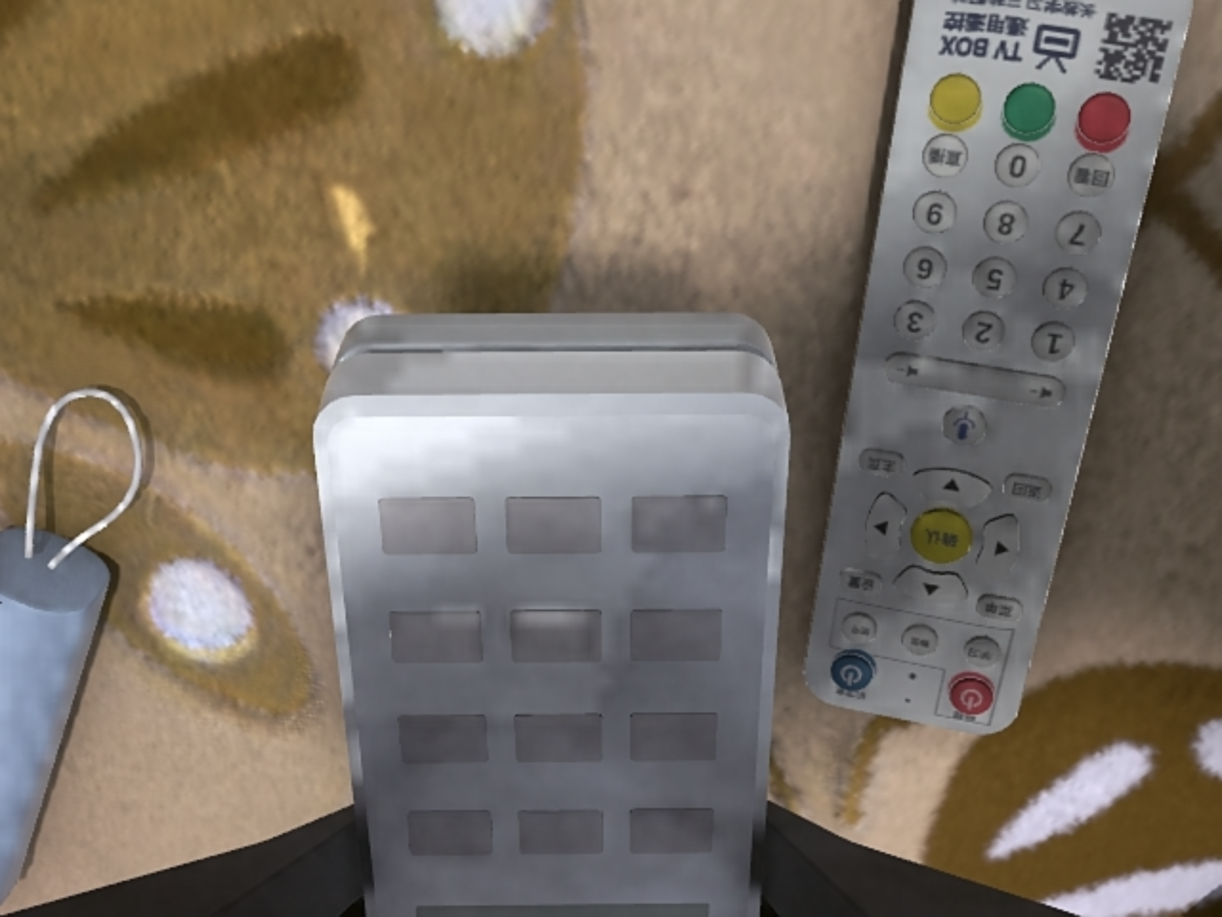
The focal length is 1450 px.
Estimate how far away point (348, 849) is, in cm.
17.0
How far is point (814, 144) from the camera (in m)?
0.26
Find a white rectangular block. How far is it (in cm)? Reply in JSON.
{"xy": [539, 763], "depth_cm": 16.6}
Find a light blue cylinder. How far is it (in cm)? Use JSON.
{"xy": [35, 700], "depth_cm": 34.0}
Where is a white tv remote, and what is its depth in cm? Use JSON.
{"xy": [942, 621], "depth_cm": 28.1}
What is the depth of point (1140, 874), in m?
0.33
